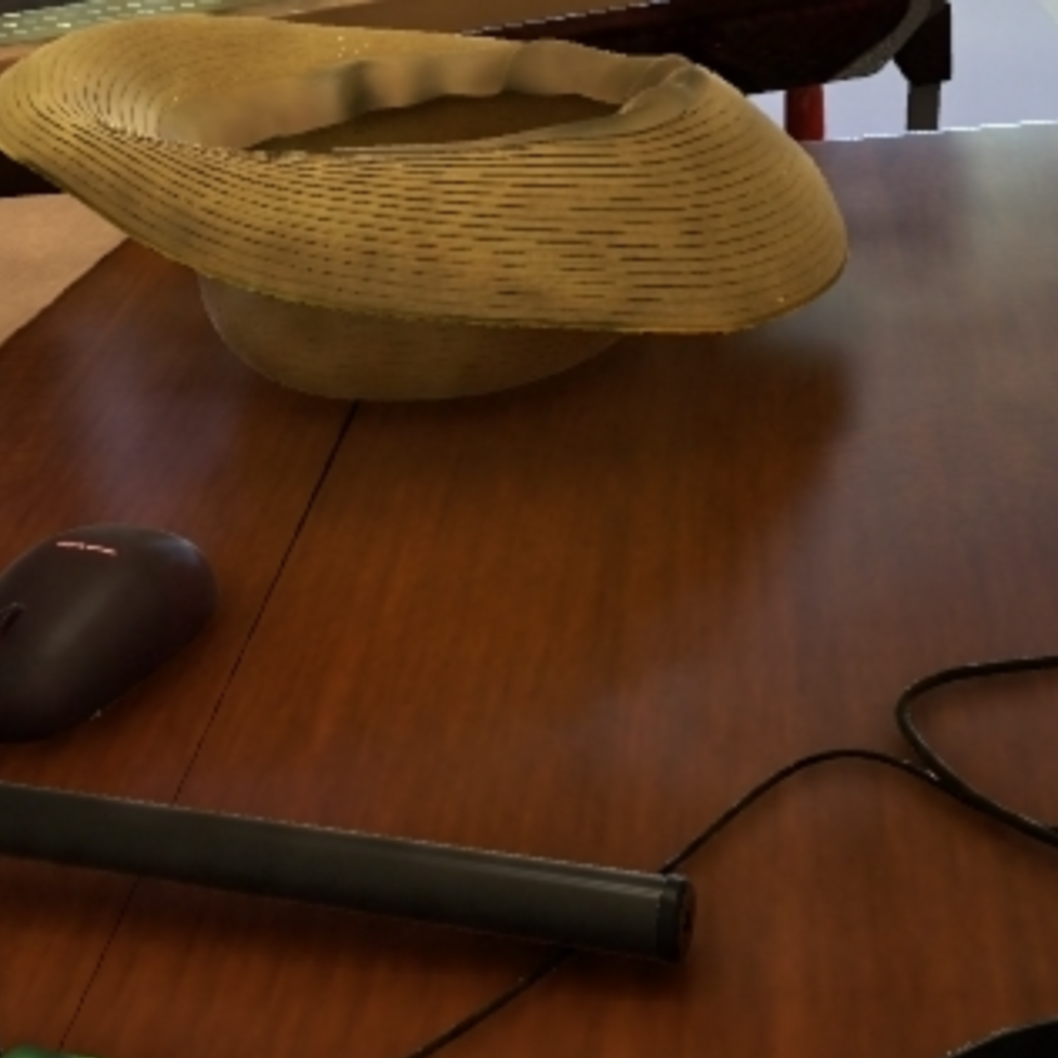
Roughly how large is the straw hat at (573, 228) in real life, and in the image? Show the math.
Physical size ~ 27.9 cm
Opposite edges: (63, 190), (850, 249)
Size in the image = sqrt((850 - 63)**2 + (249 - 190)**2) = 789 px
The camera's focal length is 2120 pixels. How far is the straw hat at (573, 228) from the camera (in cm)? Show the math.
Depth = focal length * physical size / size in the image = 2120 * 27.9 / 789 = 75.0 cm
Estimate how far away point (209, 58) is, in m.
0.865
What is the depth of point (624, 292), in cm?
69.0
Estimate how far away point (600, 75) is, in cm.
82.4
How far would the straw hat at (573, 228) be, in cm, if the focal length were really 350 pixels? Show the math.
Depth = focal length * physical size / size in the image = 350 * 27.9 / 789 = 12.4 cm
